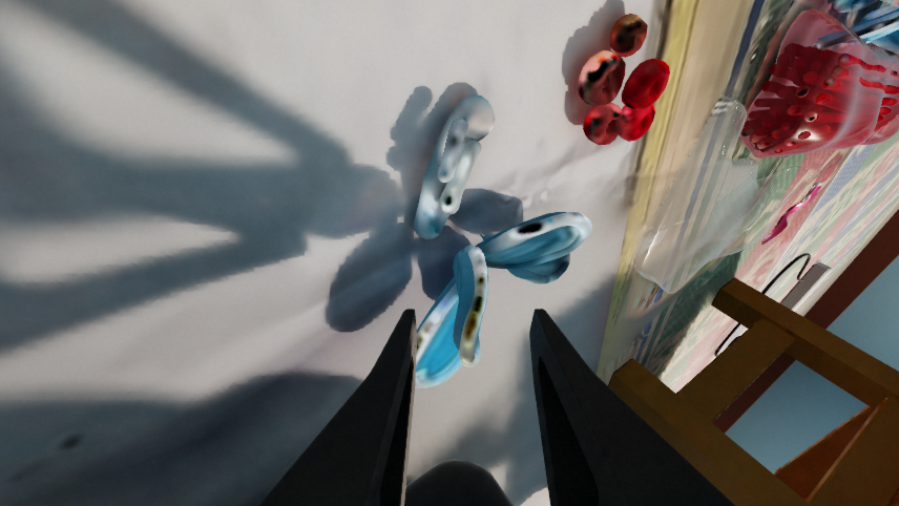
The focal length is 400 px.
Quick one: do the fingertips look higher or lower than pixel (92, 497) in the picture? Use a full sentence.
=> The fingertips are higher in the picture.
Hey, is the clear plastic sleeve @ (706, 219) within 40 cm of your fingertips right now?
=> Yep
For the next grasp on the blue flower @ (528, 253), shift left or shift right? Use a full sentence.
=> In this image, the blue flower @ (528, 253) sits on the gripper's right.
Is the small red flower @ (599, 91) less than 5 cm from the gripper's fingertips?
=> Nope
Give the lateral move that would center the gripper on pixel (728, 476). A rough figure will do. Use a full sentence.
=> To be in line with pixel (728, 476), the fingertips should slide 26 cm right.
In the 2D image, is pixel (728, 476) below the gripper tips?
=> Yep.
